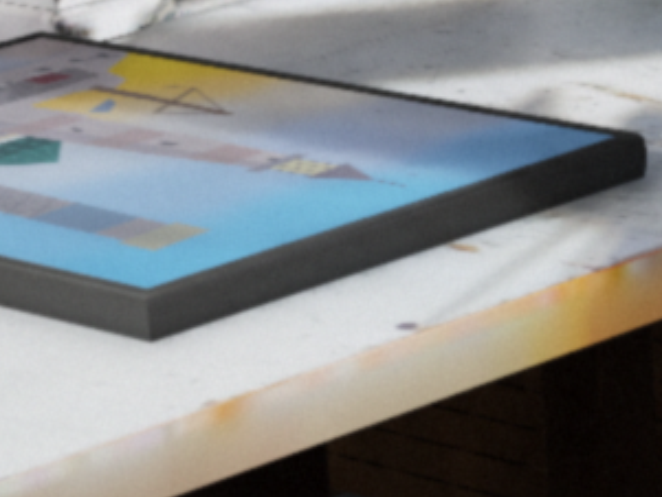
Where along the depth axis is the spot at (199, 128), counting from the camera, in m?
1.76 m.
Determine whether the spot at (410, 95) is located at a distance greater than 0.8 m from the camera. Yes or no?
Yes.
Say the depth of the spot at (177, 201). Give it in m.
1.65 m.
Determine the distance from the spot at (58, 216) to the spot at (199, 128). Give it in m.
0.13 m.
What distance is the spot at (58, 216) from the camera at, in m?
1.65 m.
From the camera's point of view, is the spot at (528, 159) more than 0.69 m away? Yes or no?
Yes.
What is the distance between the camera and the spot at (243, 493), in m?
1.70 m.
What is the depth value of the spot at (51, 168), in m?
1.71 m.
